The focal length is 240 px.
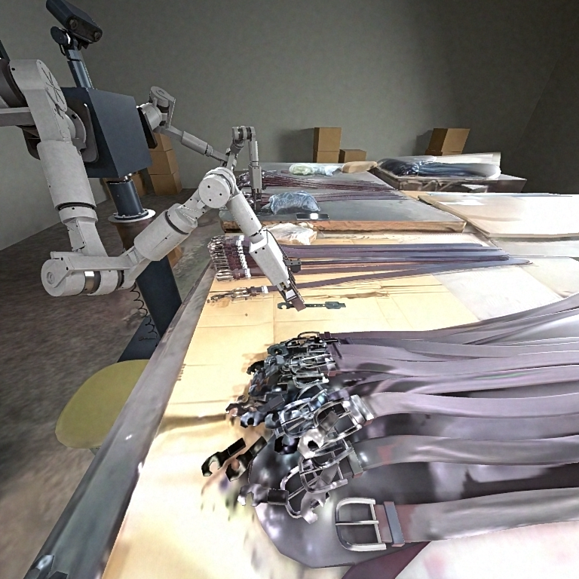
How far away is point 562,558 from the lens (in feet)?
1.001

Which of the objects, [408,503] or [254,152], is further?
[254,152]

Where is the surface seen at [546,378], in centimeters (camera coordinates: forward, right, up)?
(47.0, 50.3, -17.5)

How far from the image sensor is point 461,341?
0.576 meters

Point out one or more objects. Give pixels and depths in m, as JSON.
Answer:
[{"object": "flat cardboard", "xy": [538, 215], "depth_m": 1.281}, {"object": "purple belt", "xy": [493, 249], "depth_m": 0.973}]

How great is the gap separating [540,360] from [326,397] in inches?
19.42

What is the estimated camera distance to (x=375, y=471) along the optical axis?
0.354 m

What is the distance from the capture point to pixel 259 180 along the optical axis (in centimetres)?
112.7

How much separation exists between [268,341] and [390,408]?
12.64 inches

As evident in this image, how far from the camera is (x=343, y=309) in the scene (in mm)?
712

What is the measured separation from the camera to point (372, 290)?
0.794 m

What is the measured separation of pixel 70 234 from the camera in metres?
0.439

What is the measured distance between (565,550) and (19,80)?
1077mm

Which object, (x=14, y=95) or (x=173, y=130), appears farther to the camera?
(x=173, y=130)

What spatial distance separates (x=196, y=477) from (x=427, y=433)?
1.233 feet

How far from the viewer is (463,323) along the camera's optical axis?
26.15 inches

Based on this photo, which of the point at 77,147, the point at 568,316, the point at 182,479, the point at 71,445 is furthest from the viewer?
the point at 71,445

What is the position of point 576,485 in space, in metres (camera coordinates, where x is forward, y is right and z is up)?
(0.359, 0.430, -0.294)
